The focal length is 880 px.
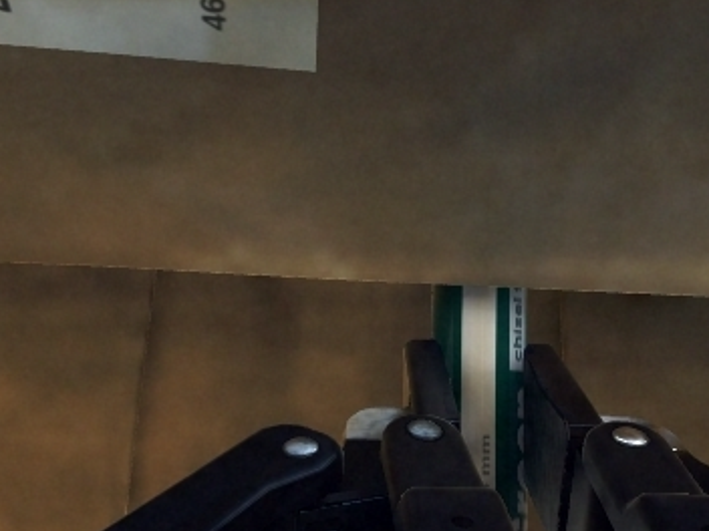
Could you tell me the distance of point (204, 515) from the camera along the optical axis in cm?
10.6

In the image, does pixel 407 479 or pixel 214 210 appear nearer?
pixel 407 479

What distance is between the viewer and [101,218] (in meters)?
0.14

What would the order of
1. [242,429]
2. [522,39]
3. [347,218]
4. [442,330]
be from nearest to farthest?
1. [522,39]
2. [347,218]
3. [442,330]
4. [242,429]

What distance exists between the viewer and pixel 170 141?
0.417 feet

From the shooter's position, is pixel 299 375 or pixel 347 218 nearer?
pixel 347 218

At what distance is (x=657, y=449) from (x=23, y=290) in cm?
16.8

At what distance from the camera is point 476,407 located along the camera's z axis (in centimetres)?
16.1

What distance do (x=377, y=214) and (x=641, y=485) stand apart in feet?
0.18

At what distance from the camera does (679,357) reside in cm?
23.6

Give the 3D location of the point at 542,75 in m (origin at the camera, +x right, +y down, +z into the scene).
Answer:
(0.024, -0.024, 0.114)

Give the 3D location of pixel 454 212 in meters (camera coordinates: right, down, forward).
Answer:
(0.016, -0.008, 0.138)

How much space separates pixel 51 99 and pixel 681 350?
0.18m

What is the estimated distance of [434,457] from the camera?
0.399 feet

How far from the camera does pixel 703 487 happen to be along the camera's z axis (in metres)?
0.13

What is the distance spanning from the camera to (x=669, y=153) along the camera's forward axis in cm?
12.5

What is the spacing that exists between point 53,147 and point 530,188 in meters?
0.07

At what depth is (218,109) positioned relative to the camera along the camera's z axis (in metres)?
0.12

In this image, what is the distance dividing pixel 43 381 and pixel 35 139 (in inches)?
4.44

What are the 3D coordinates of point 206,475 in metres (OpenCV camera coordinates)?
(-0.019, 0.027, 0.114)

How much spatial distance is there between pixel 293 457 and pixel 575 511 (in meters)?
0.05

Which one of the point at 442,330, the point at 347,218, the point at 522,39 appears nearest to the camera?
the point at 522,39

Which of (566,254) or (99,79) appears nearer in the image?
(99,79)
